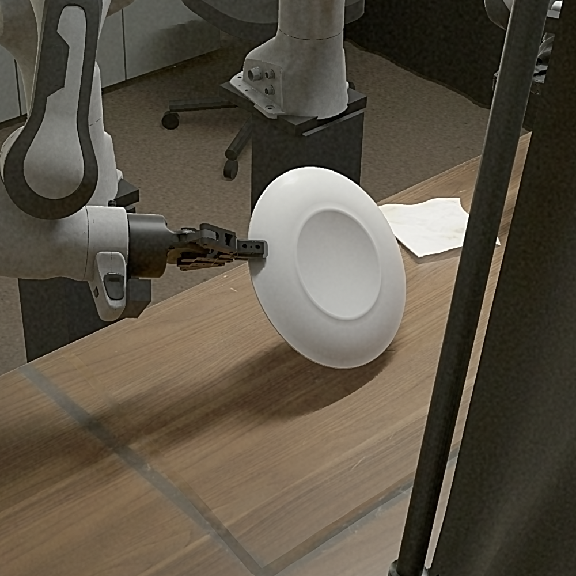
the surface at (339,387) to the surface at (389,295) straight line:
0.14 metres
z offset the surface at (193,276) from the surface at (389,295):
1.72 metres
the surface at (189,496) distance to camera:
1.48 metres
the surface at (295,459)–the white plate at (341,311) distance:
0.20 metres
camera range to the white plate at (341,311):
1.62 metres
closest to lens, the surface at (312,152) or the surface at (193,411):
the surface at (193,411)
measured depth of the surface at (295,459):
1.54 metres
